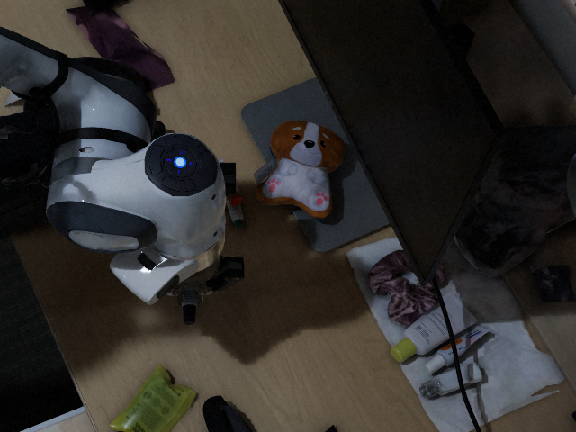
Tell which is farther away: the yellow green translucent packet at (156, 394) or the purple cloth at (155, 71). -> The purple cloth
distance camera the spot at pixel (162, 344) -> 4.6 feet
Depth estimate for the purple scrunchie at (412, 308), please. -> 4.7 feet
